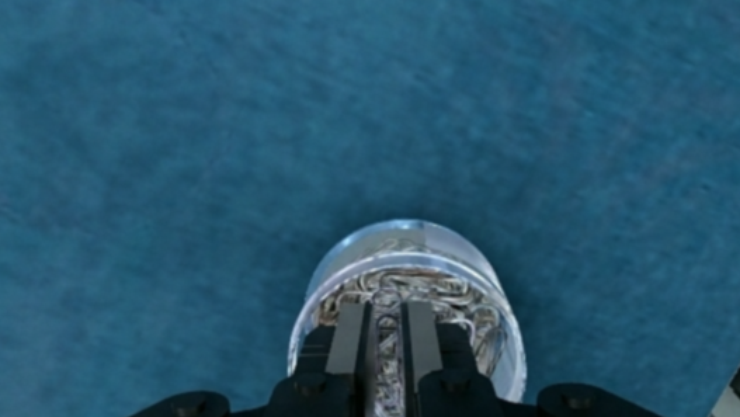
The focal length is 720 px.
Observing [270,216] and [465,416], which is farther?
[270,216]

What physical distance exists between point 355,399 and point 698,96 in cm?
13.0

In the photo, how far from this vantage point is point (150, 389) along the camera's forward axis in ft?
0.71

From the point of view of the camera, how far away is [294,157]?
20.0 cm

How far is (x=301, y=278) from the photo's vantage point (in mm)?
208

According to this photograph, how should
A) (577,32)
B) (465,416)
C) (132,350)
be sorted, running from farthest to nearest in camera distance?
(132,350)
(577,32)
(465,416)

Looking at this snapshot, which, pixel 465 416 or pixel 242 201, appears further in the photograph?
pixel 242 201

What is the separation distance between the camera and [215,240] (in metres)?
0.21

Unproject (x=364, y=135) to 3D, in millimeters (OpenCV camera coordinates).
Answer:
(-2, -20, 198)

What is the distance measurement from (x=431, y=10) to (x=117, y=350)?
0.13m

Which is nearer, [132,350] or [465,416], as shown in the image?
[465,416]

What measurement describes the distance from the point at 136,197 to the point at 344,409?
11.7 cm

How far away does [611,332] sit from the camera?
0.685 ft

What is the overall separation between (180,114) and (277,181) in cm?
3.2

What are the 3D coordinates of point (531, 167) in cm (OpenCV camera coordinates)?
(4.5, -1.1, 19.8)

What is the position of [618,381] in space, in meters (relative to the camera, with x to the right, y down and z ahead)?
(0.073, 0.051, 0.212)

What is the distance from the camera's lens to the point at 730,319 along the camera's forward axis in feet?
0.68

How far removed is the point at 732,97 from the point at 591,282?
6.3 centimetres

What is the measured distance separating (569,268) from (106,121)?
13.5cm

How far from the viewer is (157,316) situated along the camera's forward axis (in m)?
0.21

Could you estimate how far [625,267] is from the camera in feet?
0.67

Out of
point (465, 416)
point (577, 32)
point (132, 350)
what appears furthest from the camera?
point (132, 350)

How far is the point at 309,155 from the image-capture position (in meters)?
0.20
